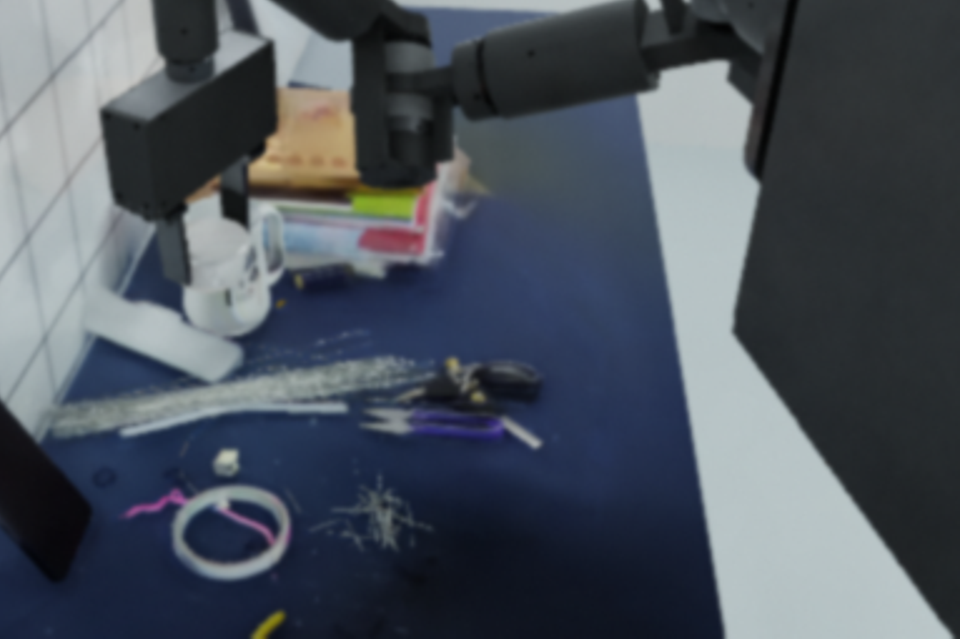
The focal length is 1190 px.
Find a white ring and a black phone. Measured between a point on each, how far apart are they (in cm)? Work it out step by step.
White ring: at (251, 570), depth: about 87.2 cm
Black phone: at (28, 514), depth: about 86.3 cm
Difference across the image: about 16.7 cm
Depth difference = 87.2 - 86.3 = 0.9 cm
Straight-line distance = sqrt(difference across the image^2 + depth difference^2) = sqrt(16.7^2 + 0.9^2) = 16.7 cm
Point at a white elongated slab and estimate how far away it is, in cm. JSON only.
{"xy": [176, 352], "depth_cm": 110.5}
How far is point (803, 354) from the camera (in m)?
0.615
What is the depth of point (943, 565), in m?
0.508
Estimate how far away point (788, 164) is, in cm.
61.5
